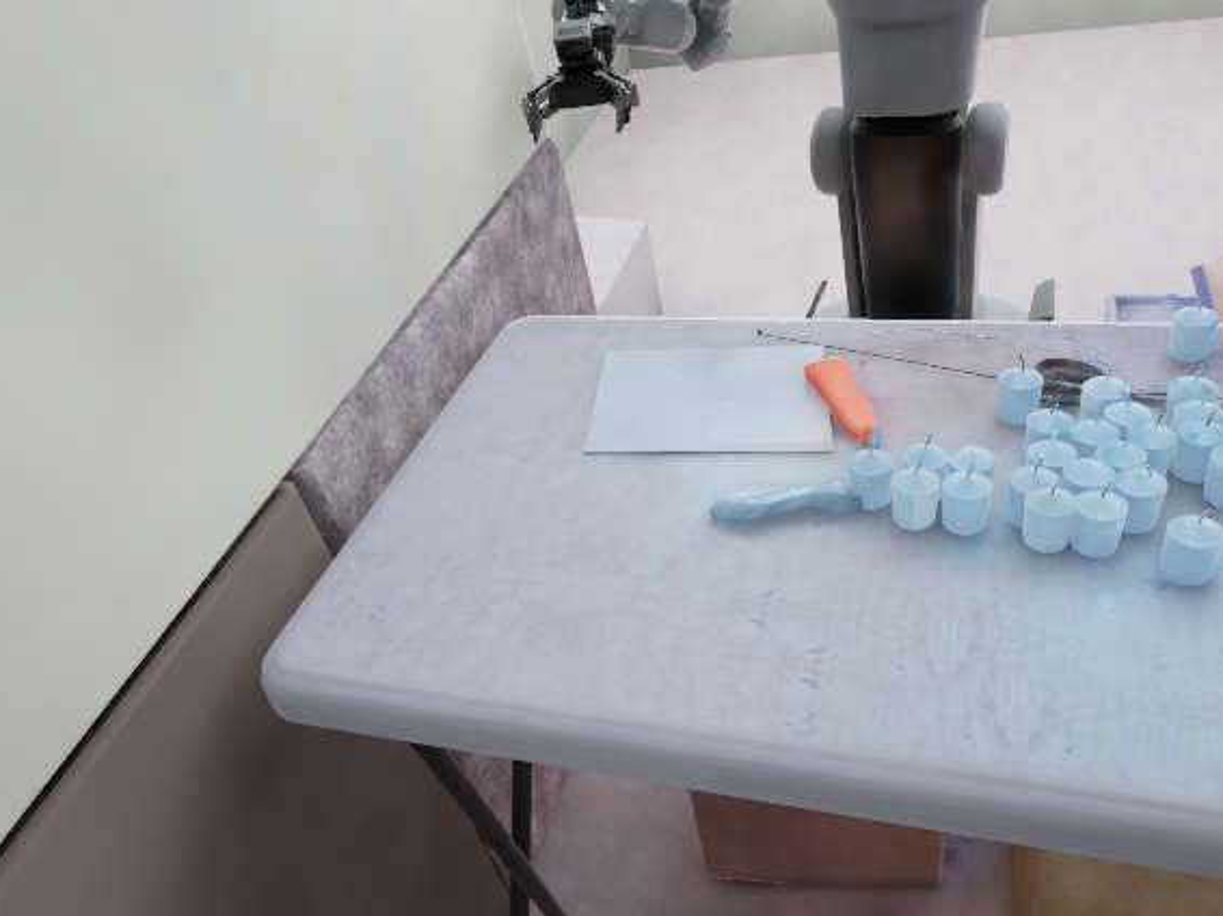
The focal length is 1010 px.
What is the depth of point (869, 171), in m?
1.454
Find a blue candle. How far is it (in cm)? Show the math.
Location: (1191, 325)
Endpoints: (1181, 360), (1200, 304)
Span in pixels = √((1200 - 1181)² + (360 - 304)²) = 59 px
Physical span ≈ 5.3 cm
Depth = focal length · physical span / span in pixels = 1010 · 5.3 / 59 = 90.7 cm
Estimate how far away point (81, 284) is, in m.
0.705
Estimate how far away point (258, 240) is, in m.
0.873
